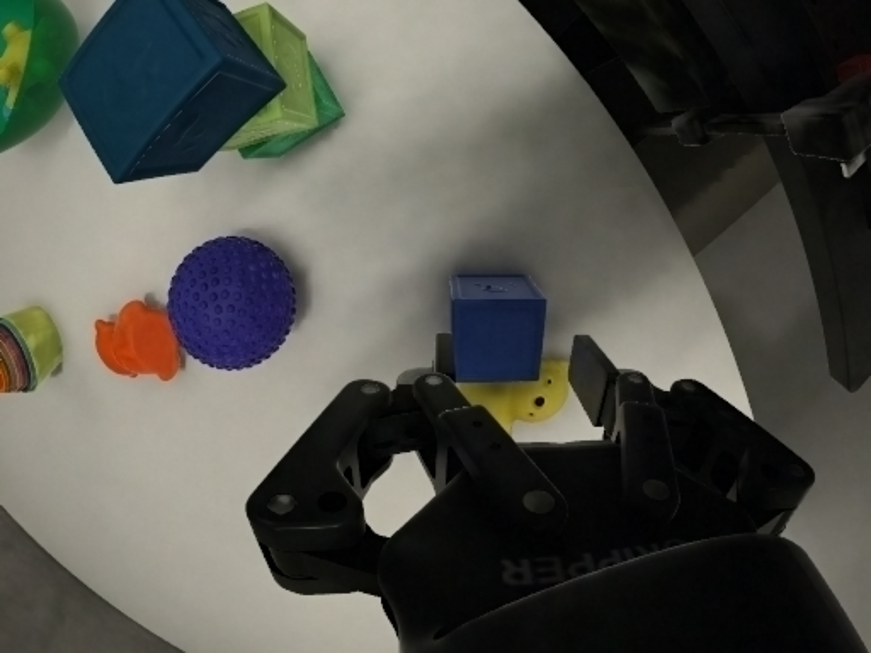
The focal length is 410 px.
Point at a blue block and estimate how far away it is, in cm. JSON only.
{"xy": [487, 346], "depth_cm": 23.7}
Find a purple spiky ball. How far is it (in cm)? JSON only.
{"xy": [211, 293], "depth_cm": 19.6}
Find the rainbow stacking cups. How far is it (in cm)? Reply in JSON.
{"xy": [43, 347], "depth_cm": 26.9}
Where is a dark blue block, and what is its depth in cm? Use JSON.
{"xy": [174, 114], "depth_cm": 9.0}
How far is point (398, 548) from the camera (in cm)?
6.6
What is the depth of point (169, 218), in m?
0.26
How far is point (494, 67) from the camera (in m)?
0.22
